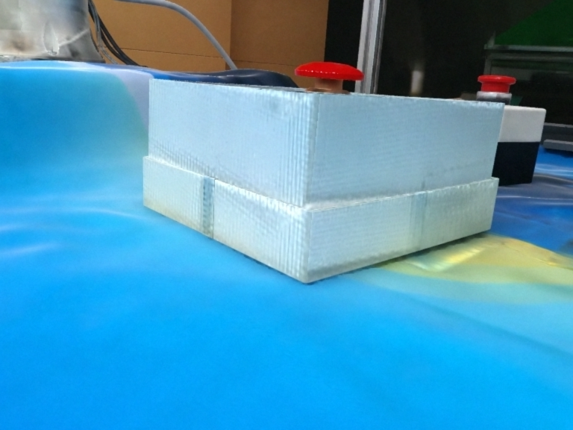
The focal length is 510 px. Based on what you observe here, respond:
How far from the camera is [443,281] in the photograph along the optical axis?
9.01 inches

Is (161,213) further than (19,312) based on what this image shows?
Yes

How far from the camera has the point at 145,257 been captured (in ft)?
0.747

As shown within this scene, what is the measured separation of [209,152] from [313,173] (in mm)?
75

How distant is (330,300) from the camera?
0.654 ft

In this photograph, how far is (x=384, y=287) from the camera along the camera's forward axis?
217 mm

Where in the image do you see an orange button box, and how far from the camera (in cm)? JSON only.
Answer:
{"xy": [330, 77], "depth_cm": 27.9}

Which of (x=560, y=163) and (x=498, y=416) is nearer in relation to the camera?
(x=498, y=416)

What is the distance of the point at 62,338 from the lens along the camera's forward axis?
0.161 m

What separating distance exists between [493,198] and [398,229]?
0.288 ft

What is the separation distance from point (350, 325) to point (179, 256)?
0.303ft

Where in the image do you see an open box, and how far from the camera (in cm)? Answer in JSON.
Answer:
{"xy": [216, 139], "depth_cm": 25.0}

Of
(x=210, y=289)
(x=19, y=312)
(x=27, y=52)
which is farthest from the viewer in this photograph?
(x=27, y=52)

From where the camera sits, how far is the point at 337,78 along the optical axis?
11.00 inches

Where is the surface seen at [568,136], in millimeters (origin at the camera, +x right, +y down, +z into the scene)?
(371, -103, 669)

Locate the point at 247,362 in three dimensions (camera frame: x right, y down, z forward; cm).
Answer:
(-1.1, 4.3, 14.9)

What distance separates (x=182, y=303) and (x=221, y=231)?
0.073m

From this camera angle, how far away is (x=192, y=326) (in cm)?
16.9

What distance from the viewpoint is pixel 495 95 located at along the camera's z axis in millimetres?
463
